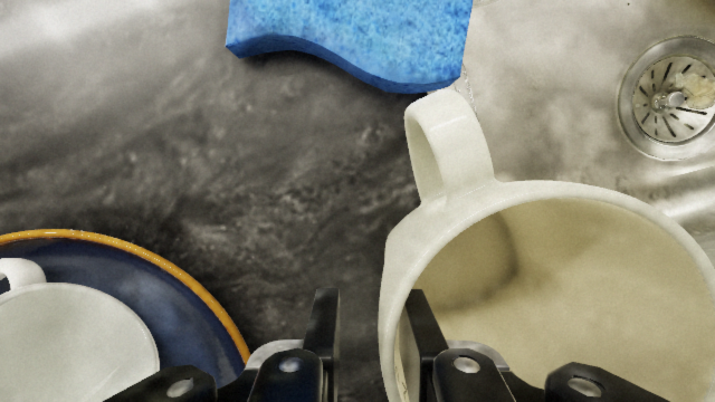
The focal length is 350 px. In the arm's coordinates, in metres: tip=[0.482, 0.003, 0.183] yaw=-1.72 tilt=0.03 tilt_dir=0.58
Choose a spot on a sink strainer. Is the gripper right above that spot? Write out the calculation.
Sink strainer: at (676, 92)
Spot straight below the gripper: (367, 245)
Error right in the picture ≈ 0.301 m
Error up in the picture ≈ 0.114 m
Picture right, in the arm's axes = (cos(yaw), sin(yaw)) = (cos(-1.72), sin(-1.72)) = (-0.149, -0.989)
Picture up, in the arm's axes = (-sin(yaw), cos(yaw)) = (0.989, -0.149)
Move = error right × picture right + error up × picture up = 0.301 × (-0.149, -0.989) + 0.114 × (0.989, -0.149) = (0.068, -0.315) m
New position = tip + move = (0.482, 0.003) + (0.068, -0.315) = (0.550, -0.312) m
Distance to move = √(0.068² + (-0.315)²) = 0.322 m
Lined up (within 0.02 m)? 0.322 ≥ 0.02, so no
